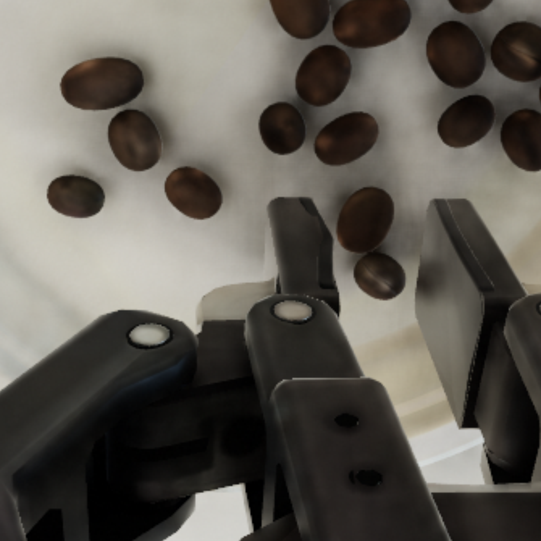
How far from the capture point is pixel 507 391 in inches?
5.24

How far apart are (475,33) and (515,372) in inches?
2.53

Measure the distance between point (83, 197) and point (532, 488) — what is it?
94mm

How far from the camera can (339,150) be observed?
0.562 feet

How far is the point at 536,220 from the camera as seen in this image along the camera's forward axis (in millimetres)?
186

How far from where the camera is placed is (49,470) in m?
0.100

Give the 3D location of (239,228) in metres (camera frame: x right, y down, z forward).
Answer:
(-0.006, -0.007, 0.182)

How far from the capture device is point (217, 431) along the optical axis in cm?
12.4

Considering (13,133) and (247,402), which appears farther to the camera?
(13,133)

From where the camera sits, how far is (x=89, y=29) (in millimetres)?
164

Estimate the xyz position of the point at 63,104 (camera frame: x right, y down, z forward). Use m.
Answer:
(-0.034, -0.027, 0.169)

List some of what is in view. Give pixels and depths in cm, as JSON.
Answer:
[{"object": "coffee bean", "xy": [380, 270], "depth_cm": 18.2}]

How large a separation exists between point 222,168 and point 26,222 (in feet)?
0.116

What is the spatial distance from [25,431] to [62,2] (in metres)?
0.084

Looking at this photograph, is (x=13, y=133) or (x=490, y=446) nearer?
(x=490, y=446)

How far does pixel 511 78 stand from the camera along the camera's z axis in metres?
0.170

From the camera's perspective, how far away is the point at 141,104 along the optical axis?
0.558 ft
